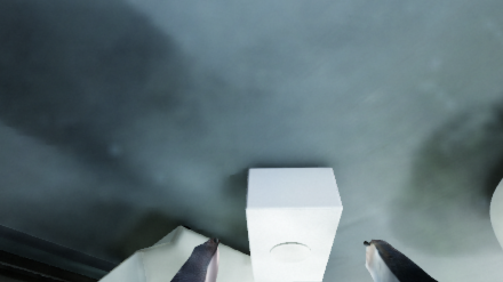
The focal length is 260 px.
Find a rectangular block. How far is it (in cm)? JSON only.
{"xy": [282, 251], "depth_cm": 12.1}
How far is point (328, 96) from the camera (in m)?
0.097
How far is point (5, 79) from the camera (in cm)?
9.3
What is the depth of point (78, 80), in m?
0.093
